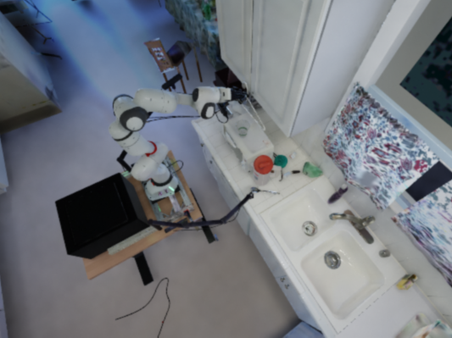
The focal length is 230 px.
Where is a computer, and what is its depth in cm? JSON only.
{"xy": [98, 207], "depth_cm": 132.2}
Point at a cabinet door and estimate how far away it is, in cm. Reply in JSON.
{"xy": [281, 21], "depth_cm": 84.6}
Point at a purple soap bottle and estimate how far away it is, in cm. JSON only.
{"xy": [339, 195], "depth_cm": 145.9}
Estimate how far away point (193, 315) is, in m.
2.033
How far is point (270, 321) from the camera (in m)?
2.035
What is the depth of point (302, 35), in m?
0.798
